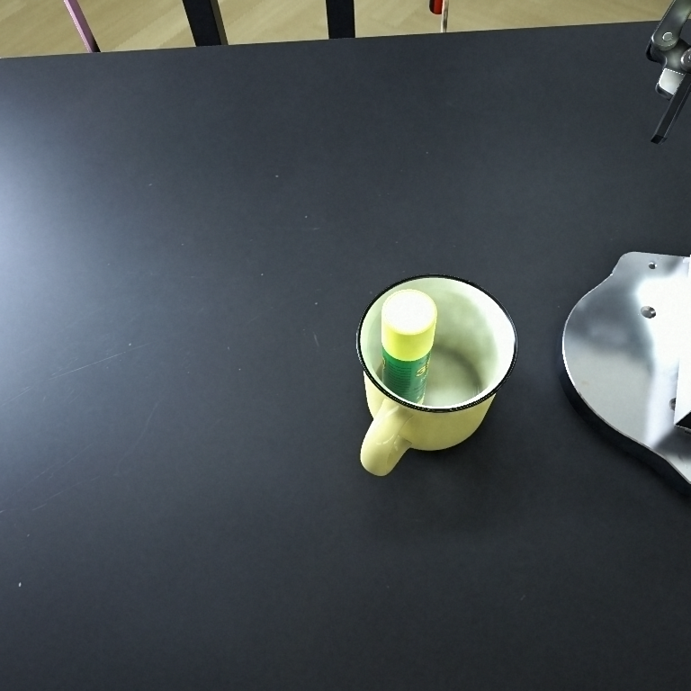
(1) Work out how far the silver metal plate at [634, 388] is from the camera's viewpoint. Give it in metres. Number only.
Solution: 0.390
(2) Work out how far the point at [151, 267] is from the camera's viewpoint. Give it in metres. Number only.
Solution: 0.491
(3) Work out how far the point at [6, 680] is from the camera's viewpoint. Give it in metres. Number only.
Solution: 0.342
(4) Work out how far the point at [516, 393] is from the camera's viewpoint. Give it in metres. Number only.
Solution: 0.415
